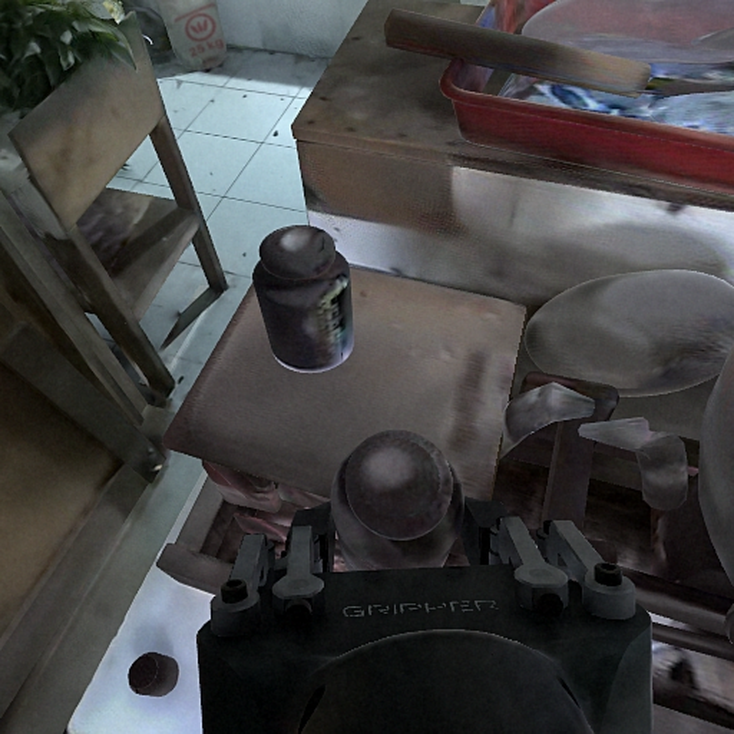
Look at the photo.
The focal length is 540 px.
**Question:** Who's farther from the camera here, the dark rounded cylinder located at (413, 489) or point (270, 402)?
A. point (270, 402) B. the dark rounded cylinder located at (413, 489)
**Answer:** A

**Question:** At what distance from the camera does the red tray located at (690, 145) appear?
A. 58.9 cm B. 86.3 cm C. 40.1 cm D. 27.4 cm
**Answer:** C

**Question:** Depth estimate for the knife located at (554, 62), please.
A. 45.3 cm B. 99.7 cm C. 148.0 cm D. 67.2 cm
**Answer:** A

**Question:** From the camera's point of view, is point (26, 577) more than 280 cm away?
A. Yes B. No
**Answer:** B

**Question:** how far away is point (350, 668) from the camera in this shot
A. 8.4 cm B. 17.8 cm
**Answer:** A

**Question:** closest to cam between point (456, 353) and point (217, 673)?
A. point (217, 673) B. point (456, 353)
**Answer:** A

